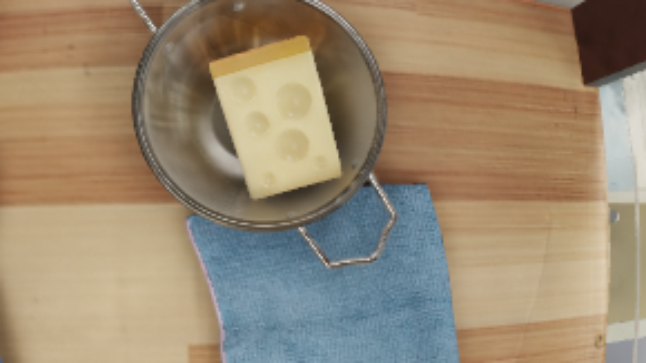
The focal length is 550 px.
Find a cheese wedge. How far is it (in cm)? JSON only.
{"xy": [277, 87], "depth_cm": 19.4}
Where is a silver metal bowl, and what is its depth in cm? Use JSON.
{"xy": [206, 25], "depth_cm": 20.9}
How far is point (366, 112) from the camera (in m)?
0.211
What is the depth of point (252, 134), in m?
0.202
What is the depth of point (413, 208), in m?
0.226
